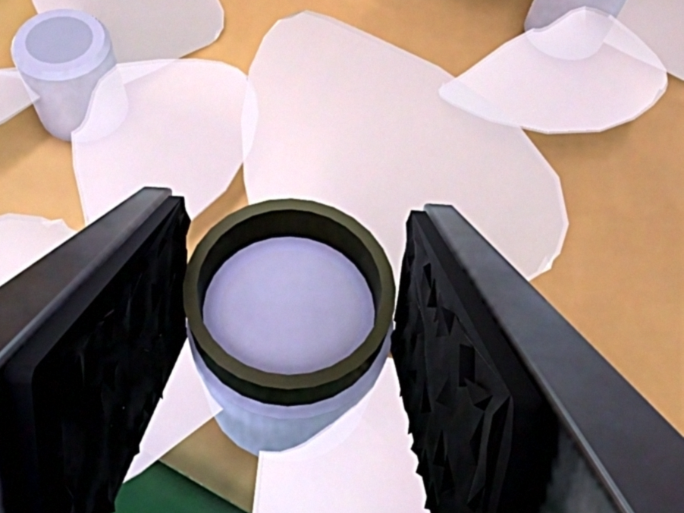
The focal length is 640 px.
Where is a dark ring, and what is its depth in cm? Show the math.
Location: (285, 391)
Edge pixels: (190, 330), (392, 272)
Size in pixels = √((392 - 190)² + (330 - 272)²) = 210 px
Actual size ≈ 2.8 cm
Distance from the camera = focal length × actual size / size in pixels = 640 × 2.8 / 210 = 8.5 cm
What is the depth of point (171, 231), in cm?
7.9
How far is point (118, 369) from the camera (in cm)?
6.0
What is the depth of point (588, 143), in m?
0.228
